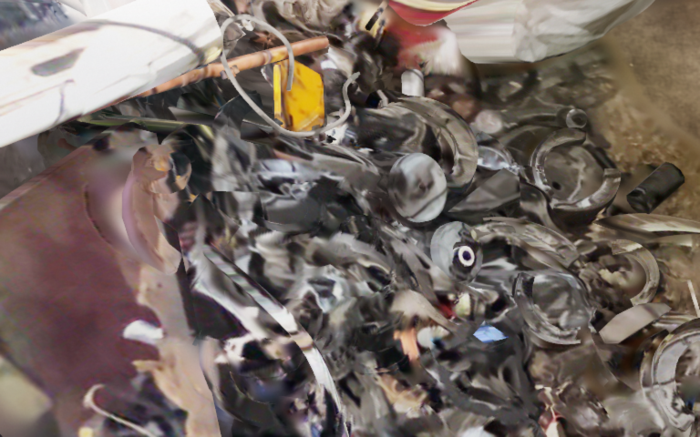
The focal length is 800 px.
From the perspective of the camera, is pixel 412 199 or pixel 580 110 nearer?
pixel 412 199

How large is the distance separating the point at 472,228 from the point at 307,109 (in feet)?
0.863

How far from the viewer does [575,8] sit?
0.990 metres

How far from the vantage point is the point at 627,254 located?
0.999 meters

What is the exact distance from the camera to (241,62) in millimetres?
1012

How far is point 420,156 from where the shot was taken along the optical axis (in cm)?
98.8

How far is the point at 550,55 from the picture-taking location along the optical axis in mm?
1092

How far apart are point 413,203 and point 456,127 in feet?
0.464

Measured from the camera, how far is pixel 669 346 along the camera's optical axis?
903 millimetres

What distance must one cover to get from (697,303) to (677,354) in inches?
4.18

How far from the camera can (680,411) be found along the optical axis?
34.62 inches

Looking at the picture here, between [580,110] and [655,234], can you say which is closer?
[655,234]

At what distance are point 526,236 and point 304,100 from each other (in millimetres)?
334

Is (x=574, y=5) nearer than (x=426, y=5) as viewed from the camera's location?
Yes

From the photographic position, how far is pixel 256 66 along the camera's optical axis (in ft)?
3.390

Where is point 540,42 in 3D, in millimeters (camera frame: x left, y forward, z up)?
(-251, 1047, 232)

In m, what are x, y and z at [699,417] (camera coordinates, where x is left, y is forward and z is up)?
(-0.381, 0.869, -0.217)
